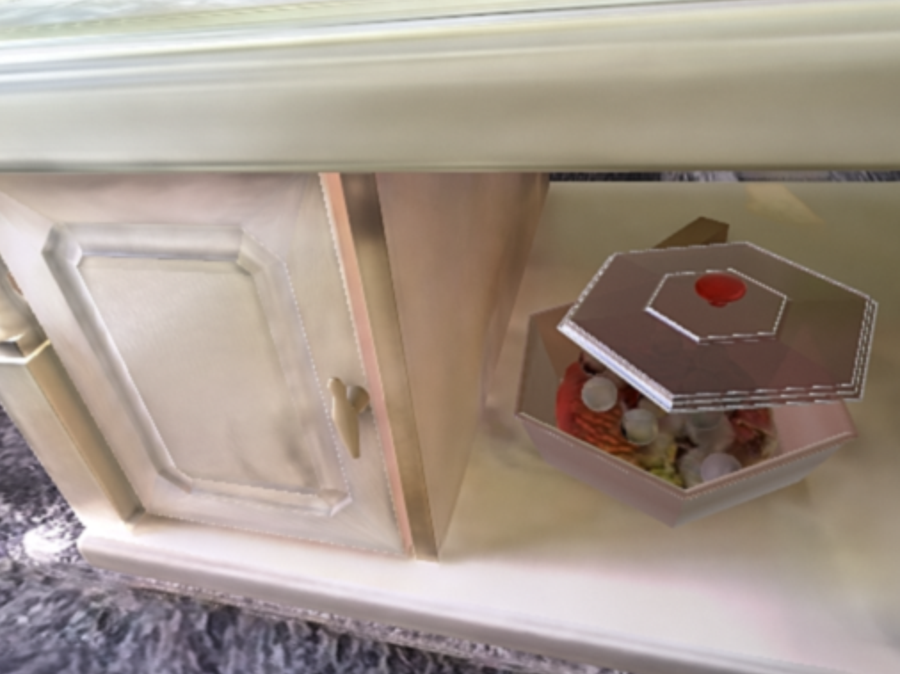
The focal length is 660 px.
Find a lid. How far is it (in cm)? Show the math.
Position in the image: (671, 299)
Edge pixels: (569, 336), (875, 317)
Apparent span = √((875 − 569)² + (336 − 317)²) = 307 px
True span ≈ 23.2 cm
Depth = focal length × true span / apparent span = 660 × 23.2 / 307 = 49.9 cm
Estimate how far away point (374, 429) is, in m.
0.392
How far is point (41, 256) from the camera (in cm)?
37.7
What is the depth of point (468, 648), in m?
0.484
